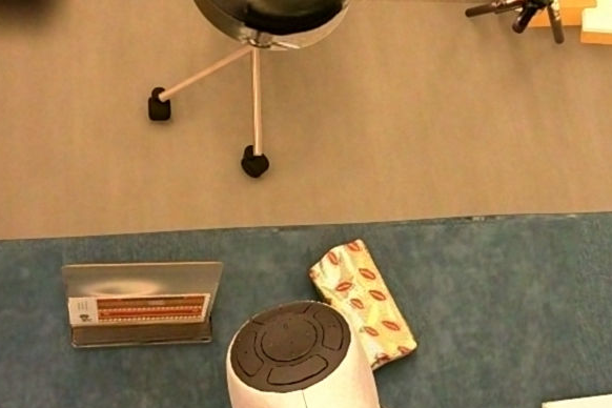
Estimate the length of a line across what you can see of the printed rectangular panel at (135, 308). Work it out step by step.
Real size ≈ 13.9 cm
Endpoints: (69, 311), (207, 305)
Apparent size = √((207 - 69)² + (311 - 305)²) = 138 px
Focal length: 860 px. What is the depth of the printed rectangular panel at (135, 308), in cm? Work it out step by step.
Distance from the camera = focal length · real size / apparent size = 860 · 13.9 / 138 = 86.6 cm
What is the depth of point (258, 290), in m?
1.002
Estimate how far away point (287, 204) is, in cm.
185.6
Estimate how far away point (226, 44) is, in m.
1.975
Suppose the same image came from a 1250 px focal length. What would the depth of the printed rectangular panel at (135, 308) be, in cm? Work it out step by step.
Distance from the camera = focal length · real size / apparent size = 1250 · 13.9 / 138 = 125.9 cm
